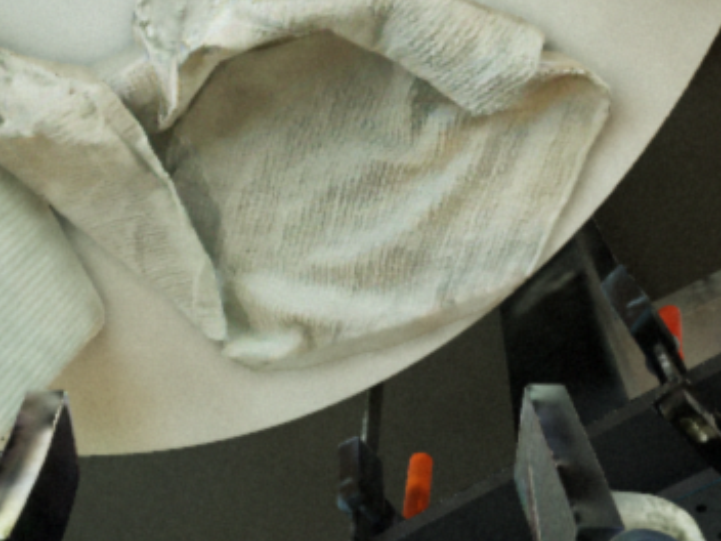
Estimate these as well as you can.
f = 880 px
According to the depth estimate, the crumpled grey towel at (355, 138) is 21.9 inches from the camera.
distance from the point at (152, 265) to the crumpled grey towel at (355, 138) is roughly 6.9 inches
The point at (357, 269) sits 23.4 inches from the camera.
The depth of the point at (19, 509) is 5.1 inches.
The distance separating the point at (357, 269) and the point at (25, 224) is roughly 8.9 inches.
